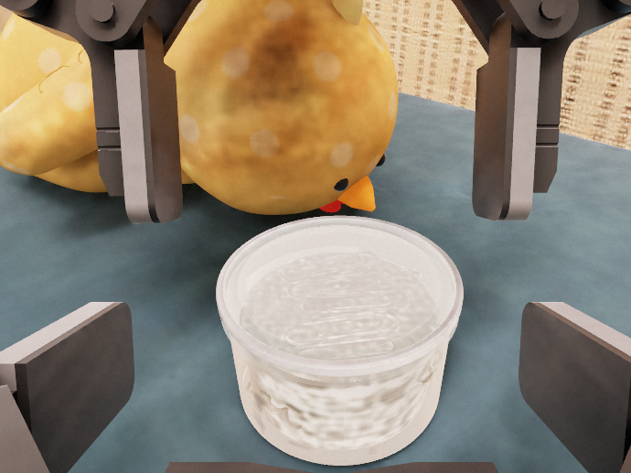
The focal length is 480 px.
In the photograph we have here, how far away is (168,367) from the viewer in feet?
0.477

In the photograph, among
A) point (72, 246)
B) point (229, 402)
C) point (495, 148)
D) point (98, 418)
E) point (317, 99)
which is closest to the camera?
point (98, 418)

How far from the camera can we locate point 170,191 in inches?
4.70

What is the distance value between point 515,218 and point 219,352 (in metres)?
0.094

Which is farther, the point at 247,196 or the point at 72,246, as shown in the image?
the point at 72,246

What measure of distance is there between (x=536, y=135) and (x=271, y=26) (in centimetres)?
9.2

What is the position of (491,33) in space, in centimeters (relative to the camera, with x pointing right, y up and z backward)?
(4.3, 5.0, -11.9)

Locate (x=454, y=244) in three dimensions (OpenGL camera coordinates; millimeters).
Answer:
(57, -3, -196)

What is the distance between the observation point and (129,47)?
10.8 centimetres

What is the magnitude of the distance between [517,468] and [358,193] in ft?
0.363

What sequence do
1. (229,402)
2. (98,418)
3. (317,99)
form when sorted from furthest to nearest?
(317,99) > (229,402) > (98,418)

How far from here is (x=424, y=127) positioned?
12.29 inches

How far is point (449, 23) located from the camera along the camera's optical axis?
628 mm

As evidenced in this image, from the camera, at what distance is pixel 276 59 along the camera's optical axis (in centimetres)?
15.6

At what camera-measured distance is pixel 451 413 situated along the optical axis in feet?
0.420

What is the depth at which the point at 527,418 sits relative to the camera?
0.413 ft

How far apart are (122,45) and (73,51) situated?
0.328ft

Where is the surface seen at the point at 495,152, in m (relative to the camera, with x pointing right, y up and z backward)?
(0.042, 0.020, -0.112)

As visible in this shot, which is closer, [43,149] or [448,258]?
[448,258]

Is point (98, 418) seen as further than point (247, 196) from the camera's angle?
No

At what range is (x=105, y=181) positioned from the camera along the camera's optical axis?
11.2 cm

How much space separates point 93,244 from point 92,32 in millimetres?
121
